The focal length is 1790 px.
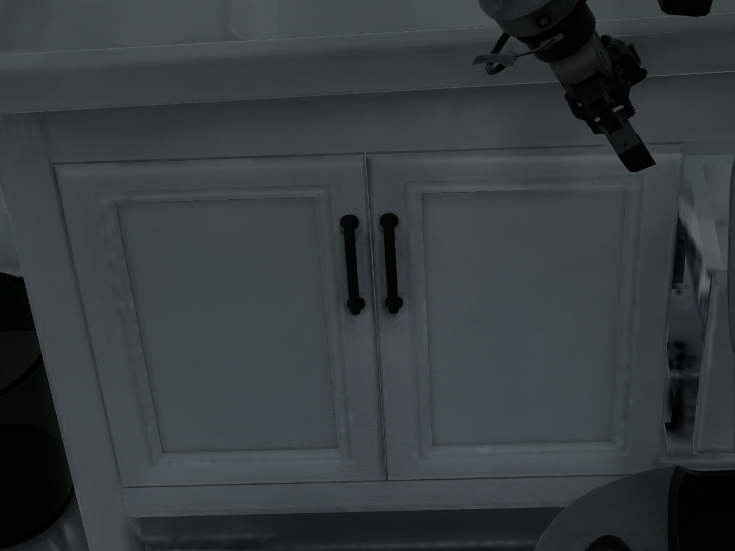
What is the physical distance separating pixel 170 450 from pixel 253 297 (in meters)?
0.248

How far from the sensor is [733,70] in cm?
157.2

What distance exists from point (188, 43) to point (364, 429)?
51.9cm

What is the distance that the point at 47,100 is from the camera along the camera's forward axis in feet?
5.169

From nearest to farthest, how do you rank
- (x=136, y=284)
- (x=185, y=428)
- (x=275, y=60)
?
(x=275, y=60)
(x=136, y=284)
(x=185, y=428)

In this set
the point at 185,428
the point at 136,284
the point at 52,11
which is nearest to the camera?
the point at 52,11

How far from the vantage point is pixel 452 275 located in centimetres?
176.7

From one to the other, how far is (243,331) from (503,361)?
0.270 m

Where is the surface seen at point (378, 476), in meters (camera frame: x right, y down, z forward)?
(0.012, 0.220, 1.957)

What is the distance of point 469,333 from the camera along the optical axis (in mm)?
1819

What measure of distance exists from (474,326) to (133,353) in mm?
351

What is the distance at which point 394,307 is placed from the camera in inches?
69.26

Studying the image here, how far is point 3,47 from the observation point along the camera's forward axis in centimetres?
158.9

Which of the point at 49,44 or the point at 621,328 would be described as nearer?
the point at 49,44

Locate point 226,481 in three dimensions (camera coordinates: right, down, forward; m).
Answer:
(-0.155, 0.227, 1.966)

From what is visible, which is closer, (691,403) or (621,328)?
(621,328)

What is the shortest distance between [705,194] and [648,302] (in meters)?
0.133

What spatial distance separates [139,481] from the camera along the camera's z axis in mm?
1968

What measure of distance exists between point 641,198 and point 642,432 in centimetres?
32.2

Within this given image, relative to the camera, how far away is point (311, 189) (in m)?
1.691

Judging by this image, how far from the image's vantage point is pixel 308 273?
176.8cm

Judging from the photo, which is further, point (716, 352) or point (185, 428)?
point (185, 428)

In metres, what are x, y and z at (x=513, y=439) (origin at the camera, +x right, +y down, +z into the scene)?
(0.157, 0.176, 1.923)
